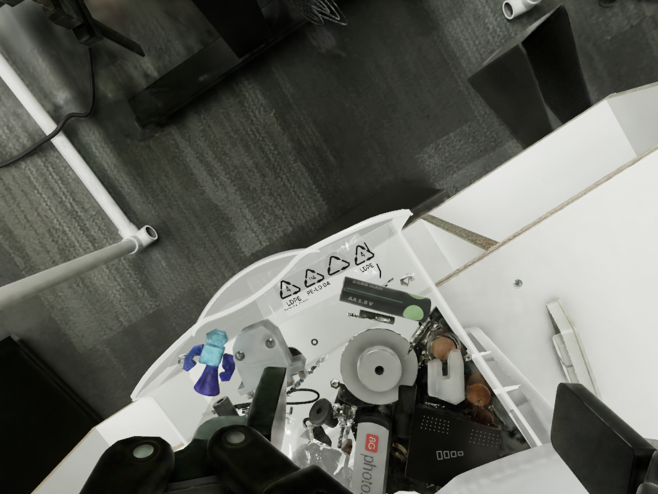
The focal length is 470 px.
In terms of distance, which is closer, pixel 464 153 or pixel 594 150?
pixel 594 150

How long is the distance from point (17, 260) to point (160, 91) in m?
0.571

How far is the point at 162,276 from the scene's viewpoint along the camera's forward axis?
119.1 centimetres

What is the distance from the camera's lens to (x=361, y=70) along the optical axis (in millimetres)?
1111

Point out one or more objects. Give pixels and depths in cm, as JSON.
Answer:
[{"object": "white clip", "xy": [449, 383], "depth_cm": 25.6}, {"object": "metal pulley", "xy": [366, 359], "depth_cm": 25.8}, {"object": "battery", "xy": [391, 306], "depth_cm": 25.5}]

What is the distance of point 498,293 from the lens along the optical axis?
38.3 centimetres

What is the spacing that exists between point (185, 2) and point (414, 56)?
543mm

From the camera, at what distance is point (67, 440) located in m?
1.141

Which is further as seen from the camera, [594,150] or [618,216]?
[594,150]

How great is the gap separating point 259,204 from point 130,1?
1.799 ft

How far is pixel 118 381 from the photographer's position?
1236 mm

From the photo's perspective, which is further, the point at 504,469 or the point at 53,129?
the point at 53,129

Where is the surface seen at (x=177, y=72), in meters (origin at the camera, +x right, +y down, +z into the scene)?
(-0.340, -0.392, 1.061)

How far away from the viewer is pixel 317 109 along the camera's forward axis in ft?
3.691

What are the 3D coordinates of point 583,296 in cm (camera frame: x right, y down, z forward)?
(20.6, 4.0, 38.3)

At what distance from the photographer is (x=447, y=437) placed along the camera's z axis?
261 mm

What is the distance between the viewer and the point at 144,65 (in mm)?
1112

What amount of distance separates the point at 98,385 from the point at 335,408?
117.8 centimetres
